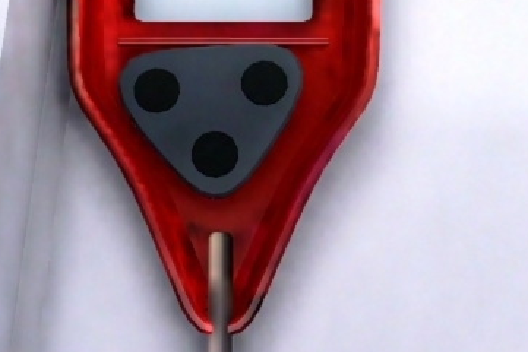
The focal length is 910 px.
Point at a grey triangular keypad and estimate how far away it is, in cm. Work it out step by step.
Pixel: (196, 129)
Edge pixels: (155, 153), (265, 43)
Apparent span = √((265 - 155)² + (153 - 43)²) = 156 px
True span ≈ 2.2 cm
Depth = focal length × true span / apparent span = 910 × 2.2 / 156 = 12.8 cm
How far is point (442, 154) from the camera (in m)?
0.128
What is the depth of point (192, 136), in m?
0.125
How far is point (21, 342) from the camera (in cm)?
12.2
